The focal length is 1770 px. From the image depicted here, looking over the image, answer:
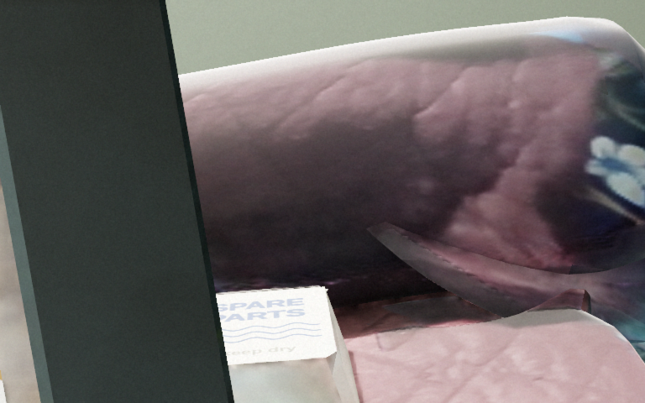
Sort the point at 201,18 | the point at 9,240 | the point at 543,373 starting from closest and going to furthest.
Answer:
the point at 9,240, the point at 543,373, the point at 201,18

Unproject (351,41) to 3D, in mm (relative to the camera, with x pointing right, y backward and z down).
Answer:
(30, -1853, -167)

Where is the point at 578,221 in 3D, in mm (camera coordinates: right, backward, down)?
(117, -813, 9)

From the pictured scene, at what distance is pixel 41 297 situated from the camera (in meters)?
0.338

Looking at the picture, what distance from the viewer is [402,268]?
82.9cm

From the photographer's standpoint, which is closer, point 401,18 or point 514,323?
point 514,323

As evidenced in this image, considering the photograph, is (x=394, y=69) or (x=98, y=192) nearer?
(x=98, y=192)

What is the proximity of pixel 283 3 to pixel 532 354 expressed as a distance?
1105 millimetres

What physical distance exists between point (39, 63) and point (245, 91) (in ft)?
1.629

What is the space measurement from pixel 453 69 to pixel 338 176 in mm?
76

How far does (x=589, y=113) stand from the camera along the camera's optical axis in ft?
2.646

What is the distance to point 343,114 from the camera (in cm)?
81.8

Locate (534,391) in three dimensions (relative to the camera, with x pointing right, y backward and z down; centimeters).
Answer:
(8.8, -73.8, 7.9)

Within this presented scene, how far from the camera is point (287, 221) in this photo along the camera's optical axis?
81.0cm

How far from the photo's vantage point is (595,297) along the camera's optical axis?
84.4 centimetres

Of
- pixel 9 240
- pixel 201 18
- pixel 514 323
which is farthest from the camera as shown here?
pixel 201 18

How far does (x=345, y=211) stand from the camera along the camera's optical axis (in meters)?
0.812

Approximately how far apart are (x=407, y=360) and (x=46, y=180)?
0.462m

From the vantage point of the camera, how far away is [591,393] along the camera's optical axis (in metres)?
0.730

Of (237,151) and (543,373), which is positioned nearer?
(543,373)

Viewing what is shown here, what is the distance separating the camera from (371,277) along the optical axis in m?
0.832

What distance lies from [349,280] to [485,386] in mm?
107

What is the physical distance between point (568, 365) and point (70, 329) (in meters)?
0.446
